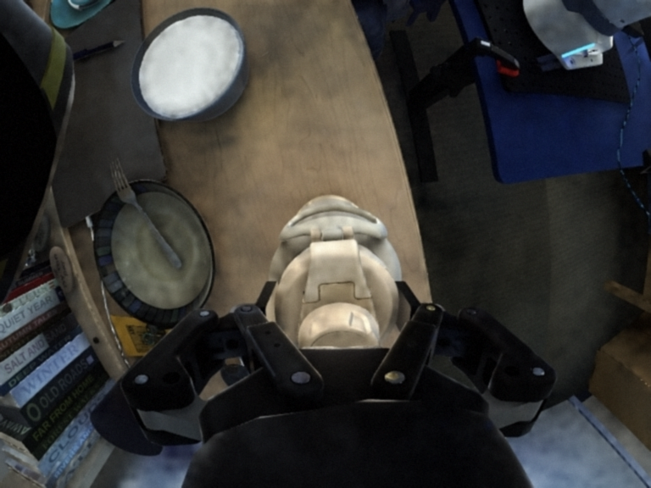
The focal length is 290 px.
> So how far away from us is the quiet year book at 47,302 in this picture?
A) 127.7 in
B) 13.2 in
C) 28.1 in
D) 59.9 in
B)
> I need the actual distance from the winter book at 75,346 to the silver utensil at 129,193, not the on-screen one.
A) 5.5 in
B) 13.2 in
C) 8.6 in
B)
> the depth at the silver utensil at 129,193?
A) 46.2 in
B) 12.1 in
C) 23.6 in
B)
